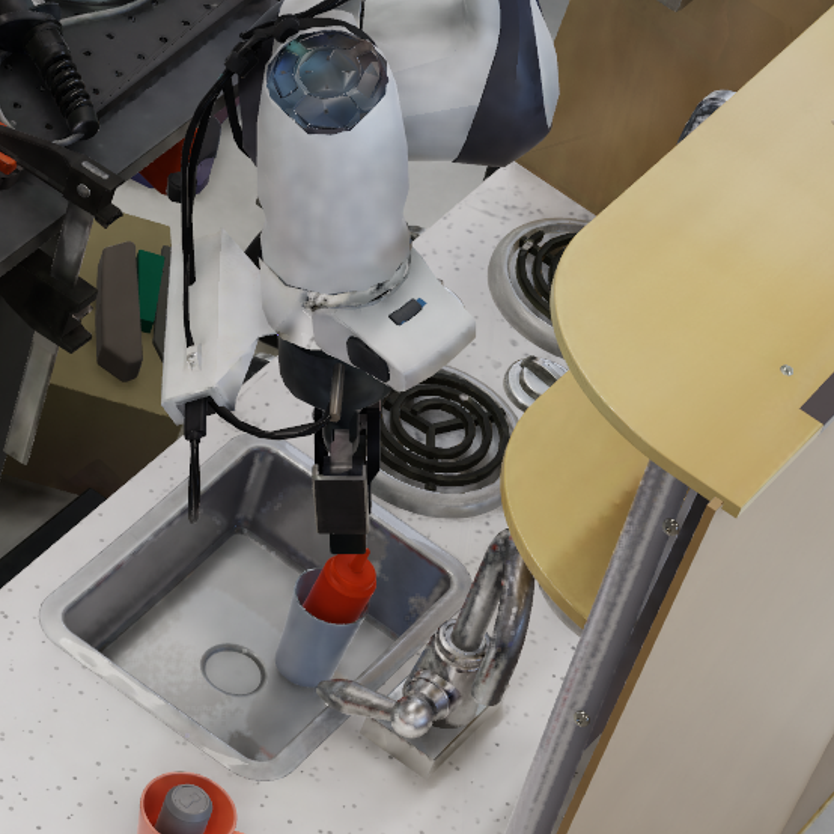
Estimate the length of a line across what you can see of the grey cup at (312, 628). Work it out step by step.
True span ≈ 4.3 cm
Edge pixels: (287, 614), (347, 647)
Apparent span = √((347 - 287)² + (647 - 614)²) = 68 px
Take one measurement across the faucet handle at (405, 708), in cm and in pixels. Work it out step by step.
True span ≈ 7.0 cm
Edge pixels: (331, 707), (447, 709)
Apparent span = √((447 - 331)² + (709 - 707)²) = 116 px
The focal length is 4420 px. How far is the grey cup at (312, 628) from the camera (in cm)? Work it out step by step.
Depth = focal length · true span / apparent span = 4420 · 4.3 / 68 = 279.5 cm
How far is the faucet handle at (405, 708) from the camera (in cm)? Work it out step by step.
Depth = focal length · true span / apparent span = 4420 · 7.0 / 116 = 266.7 cm
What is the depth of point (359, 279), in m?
2.52
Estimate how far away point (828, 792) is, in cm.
345.7
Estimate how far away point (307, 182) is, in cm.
246.5
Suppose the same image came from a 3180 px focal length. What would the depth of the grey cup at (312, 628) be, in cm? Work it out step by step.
Depth = focal length · true span / apparent span = 3180 · 4.3 / 68 = 201.1 cm
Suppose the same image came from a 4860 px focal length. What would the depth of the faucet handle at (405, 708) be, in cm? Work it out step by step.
Depth = focal length · true span / apparent span = 4860 · 7.0 / 116 = 293.3 cm
